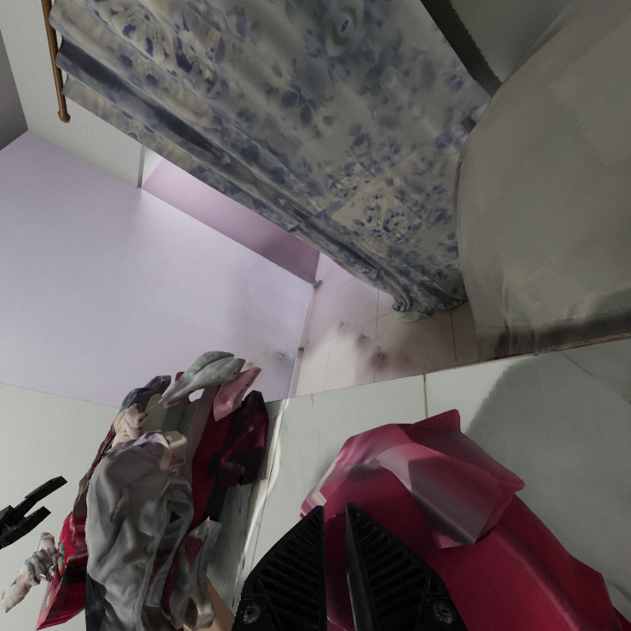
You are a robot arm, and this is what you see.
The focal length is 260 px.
What is the distance between the grey garment at (130, 563) and the pale floral cloth at (201, 370), measured point to point (inches)?
Answer:
I'd say 14.2 inches.
Does the grey garment at (130, 563) lie beyond 30 inches of the camera? Reply YES or NO.
Answer:
NO
depth from camera for the pale floral cloth at (201, 370)
(in inches)
Answer:
It's about 26.6 inches away.
The cream garment at (126, 428) — depth (inches)?
Answer:
The cream garment at (126, 428) sits about 20.0 inches away.
Is the printed cloth at (29, 573) less than 8 inches out from the lens? Reply YES or NO.
Answer:
NO
How far into the scene is the red patterned cloth at (63, 605), counting from the camera (inches)?
Answer:
Estimated at 16.2 inches.
